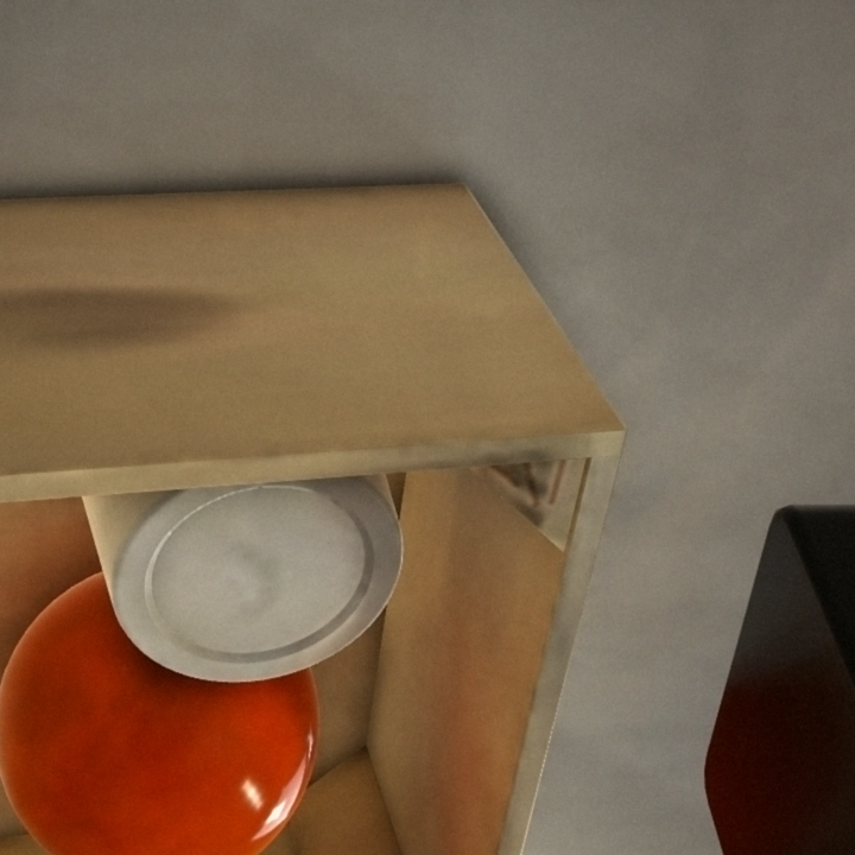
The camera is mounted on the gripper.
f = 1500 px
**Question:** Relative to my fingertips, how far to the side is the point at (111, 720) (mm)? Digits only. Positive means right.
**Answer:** -18

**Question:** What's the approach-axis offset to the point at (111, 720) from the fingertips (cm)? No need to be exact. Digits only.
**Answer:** 8

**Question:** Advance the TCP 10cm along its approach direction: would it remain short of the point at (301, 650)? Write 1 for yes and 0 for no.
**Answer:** 0

